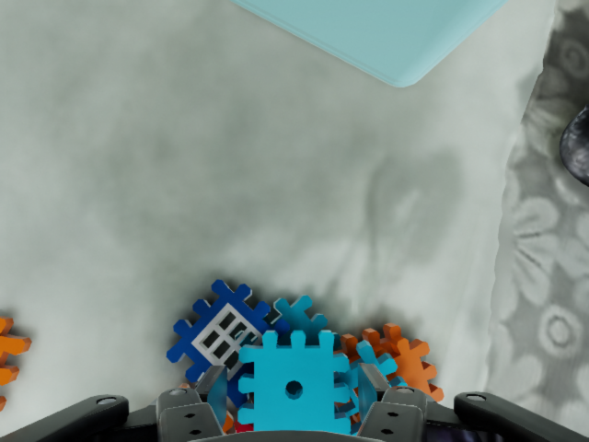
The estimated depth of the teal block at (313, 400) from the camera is 0.157 metres.
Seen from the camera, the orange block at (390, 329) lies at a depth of 0.187 metres.
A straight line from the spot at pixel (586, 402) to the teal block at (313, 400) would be 0.179 metres long.
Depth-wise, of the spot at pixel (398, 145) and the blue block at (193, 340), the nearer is the blue block at (193, 340).
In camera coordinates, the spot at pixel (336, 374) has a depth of 0.168 metres.
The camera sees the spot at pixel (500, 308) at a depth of 0.217 metres.
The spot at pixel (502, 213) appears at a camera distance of 0.229 metres.
